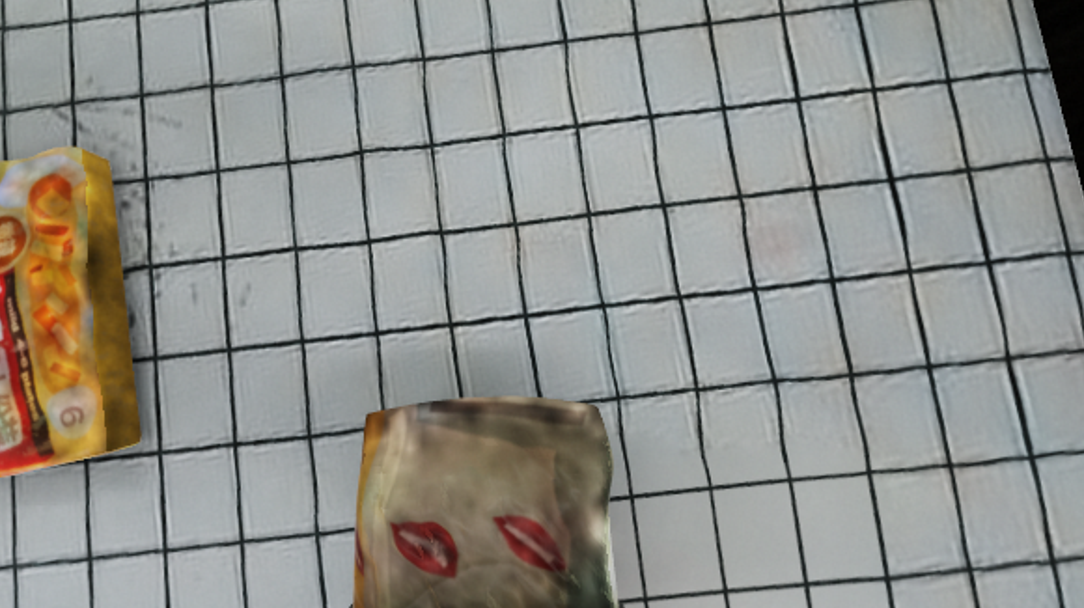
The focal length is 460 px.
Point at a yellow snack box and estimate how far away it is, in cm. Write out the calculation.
Location: (73, 342)
Endpoints: (12, 160), (47, 468)
Apparent span = √((47 - 12)² + (468 - 160)²) = 310 px
Physical span ≈ 15.3 cm
Depth = focal length × physical span / apparent span = 460 × 15.3 / 310 = 22.7 cm
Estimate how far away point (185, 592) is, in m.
0.224
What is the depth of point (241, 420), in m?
0.231
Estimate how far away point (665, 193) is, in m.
0.234
